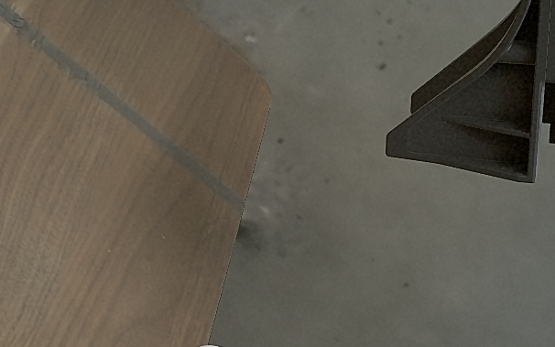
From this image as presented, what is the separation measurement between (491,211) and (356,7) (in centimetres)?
22.3

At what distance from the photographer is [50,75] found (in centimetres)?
100.4

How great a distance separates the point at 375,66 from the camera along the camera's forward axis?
1248 millimetres

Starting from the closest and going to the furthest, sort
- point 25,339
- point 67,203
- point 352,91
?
1. point 25,339
2. point 67,203
3. point 352,91

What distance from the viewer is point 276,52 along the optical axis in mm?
1252

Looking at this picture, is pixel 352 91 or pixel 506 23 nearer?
pixel 506 23

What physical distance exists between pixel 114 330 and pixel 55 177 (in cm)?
12.1

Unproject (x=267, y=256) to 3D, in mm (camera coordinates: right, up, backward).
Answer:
(-9, -77, -1340)

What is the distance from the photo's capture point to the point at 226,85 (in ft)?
3.94

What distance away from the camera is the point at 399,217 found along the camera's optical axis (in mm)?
1308

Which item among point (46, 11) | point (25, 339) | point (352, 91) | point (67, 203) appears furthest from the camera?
point (352, 91)

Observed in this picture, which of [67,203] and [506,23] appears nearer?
[506,23]

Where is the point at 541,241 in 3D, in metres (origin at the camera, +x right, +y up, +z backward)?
(0.235, -0.060, -1.304)

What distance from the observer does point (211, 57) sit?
1216 mm

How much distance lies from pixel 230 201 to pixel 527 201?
338mm

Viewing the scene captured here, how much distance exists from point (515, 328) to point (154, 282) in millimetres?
525

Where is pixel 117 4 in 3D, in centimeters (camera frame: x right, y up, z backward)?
(-12.7, 13.5, -115.7)

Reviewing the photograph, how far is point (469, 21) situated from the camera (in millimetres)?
1222

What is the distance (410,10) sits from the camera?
122.3cm

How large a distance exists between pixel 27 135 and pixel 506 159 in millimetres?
337

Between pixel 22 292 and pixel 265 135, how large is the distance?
50.0 cm

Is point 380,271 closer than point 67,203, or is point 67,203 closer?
point 67,203

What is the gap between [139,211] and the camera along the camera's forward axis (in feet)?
3.17
